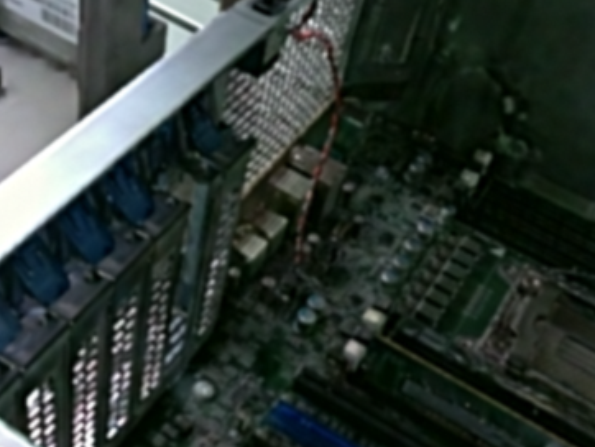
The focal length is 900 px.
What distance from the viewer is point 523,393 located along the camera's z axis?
15.78 inches

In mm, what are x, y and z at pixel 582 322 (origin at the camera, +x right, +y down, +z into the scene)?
(136, 48, 435)

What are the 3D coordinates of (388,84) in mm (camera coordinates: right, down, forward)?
(46, -70, 465)

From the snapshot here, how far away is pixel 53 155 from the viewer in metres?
0.237

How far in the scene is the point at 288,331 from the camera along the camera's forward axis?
0.401 metres

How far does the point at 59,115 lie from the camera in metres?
0.492

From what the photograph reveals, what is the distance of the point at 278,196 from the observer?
1.394ft

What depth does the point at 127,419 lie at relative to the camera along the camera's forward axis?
1.125 ft

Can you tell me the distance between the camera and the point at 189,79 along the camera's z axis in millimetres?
270

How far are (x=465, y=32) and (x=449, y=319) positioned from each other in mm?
145

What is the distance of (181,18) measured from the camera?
1.924 ft

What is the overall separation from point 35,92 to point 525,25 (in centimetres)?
26.2

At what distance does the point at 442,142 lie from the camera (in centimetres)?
50.5

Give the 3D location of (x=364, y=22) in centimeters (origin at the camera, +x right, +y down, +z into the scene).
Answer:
(3.1, -9.4, 43.3)
